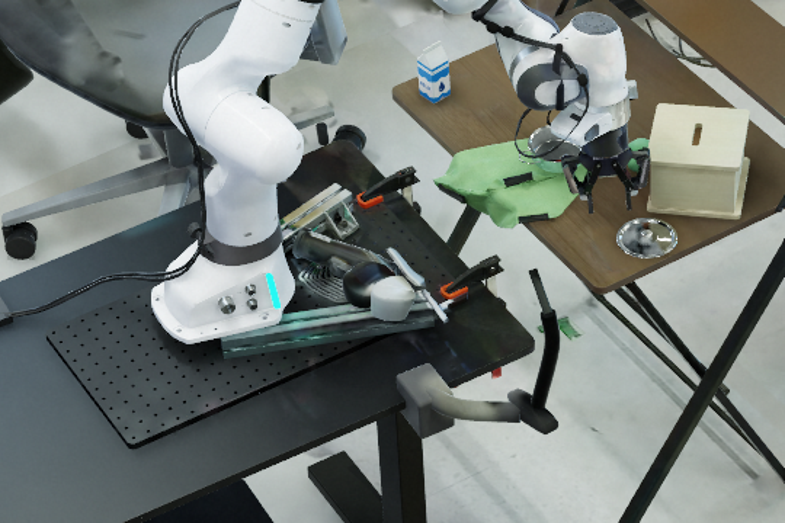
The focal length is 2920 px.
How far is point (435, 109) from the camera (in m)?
4.965
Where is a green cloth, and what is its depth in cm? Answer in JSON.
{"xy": [494, 170], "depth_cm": 482.2}
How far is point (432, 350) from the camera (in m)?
4.511
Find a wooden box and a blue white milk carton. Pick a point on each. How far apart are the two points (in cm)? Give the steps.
Wooden box: pixel (697, 183), depth ~ 467.3 cm
Blue white milk carton: pixel (433, 80), depth ~ 494.2 cm
Gap across the image ~ 44.9 cm
Depth gap = 494.2 - 467.3 = 26.9 cm
Total distance = sqrt(gap across the image**2 + depth gap**2) = sqrt(44.9**2 + 26.9**2) = 52.3 cm
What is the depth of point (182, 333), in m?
4.482
